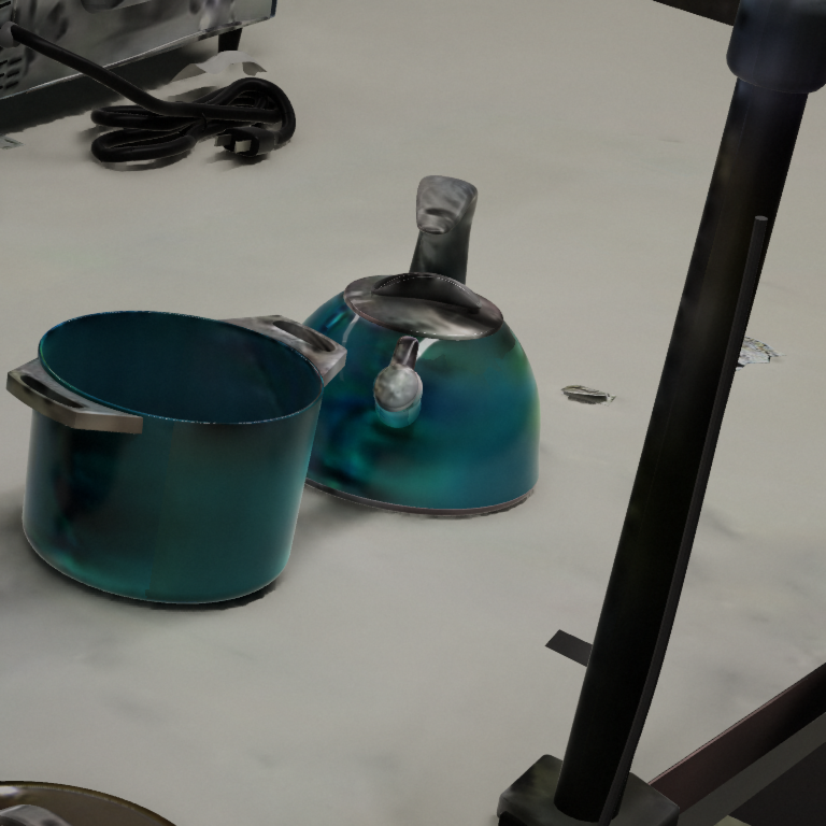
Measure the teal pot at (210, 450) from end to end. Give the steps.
True size ≈ 10.8 cm
Endpoints: (28, 452), (308, 462)
Apparent size = sqrt((308 - 28)^2 + (462 - 452)^2) = 280 px
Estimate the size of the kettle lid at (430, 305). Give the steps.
True size ≈ 7.0 cm
Endpoints: (344, 291), (503, 317)
Apparent size = sqrt((503 - 344)^2 + (317 - 291)^2) = 161 px
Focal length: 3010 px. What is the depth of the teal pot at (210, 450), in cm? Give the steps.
Distance = focal length * true size / apparent size = 3010 * 10.8 / 280 = 116.1 cm
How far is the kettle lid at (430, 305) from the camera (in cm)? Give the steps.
Distance = focal length * true size / apparent size = 3010 * 7.0 / 161 = 130.9 cm
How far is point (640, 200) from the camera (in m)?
1.743
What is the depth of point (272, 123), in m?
1.756
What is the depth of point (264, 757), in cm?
106.4
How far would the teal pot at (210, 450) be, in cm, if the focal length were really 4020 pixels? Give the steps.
Distance = focal length * true size / apparent size = 4020 * 10.8 / 280 = 155.1 cm
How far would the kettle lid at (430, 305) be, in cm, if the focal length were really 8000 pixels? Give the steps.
Distance = focal length * true size / apparent size = 8000 * 7.0 / 161 = 347.8 cm
